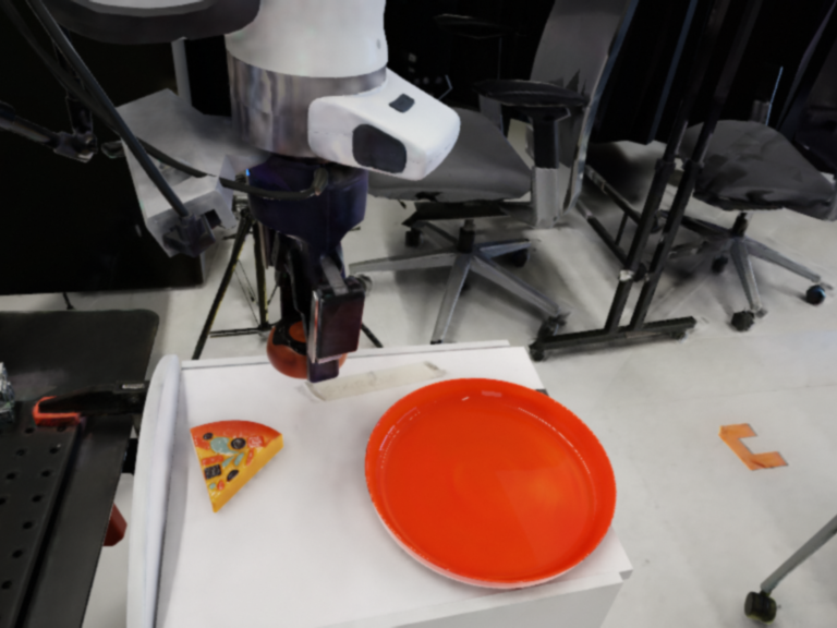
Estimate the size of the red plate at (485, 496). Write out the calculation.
Physical size ≈ 18.2 cm
Opposite edges: (366, 483), (615, 483)
Size in the image = 615 - 366 = 249 px
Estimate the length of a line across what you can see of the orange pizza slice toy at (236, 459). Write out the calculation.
Physical size ≈ 6.0 cm
Opposite edges: (200, 470), (283, 446)
Size in the image = sqrt((283 - 200)^2 + (470 - 446)^2) = 86 px
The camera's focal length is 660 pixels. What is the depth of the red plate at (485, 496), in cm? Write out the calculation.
Depth = focal length * physical size / size in the image = 660 * 18.2 / 249 = 48.2 cm
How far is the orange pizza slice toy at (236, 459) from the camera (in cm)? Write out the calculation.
Depth = focal length * physical size / size in the image = 660 * 6.0 / 86 = 46.0 cm
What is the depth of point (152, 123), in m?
0.371
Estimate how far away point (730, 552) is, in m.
1.473
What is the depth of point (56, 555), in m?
0.514
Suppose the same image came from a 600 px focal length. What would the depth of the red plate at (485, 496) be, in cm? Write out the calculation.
Depth = focal length * physical size / size in the image = 600 * 18.2 / 249 = 43.9 cm
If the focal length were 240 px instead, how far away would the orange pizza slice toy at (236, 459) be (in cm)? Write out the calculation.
Depth = focal length * physical size / size in the image = 240 * 6.0 / 86 = 16.7 cm
